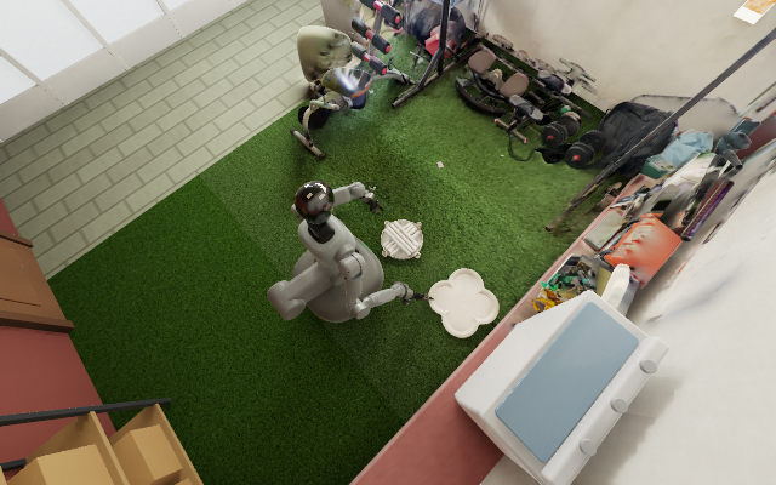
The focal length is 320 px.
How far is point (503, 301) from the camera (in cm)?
223.3
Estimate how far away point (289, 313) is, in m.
1.78
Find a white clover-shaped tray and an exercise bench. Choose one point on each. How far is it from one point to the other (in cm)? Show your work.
White clover-shaped tray: at (464, 307), depth ≈ 220.3 cm
Exercise bench: at (343, 86), depth ≈ 252.3 cm
Gap across the image ≈ 189.6 cm
Depth gap = 252.3 − 220.3 = 32.0 cm
Total distance = √(gap across the image² + depth gap²) = √(189.6² + 32.0²) = 192.3 cm
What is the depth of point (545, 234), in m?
2.41
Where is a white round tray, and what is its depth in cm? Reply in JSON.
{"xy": [405, 256], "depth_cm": 239.4}
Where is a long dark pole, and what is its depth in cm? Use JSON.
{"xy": [605, 172], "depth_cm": 230.7}
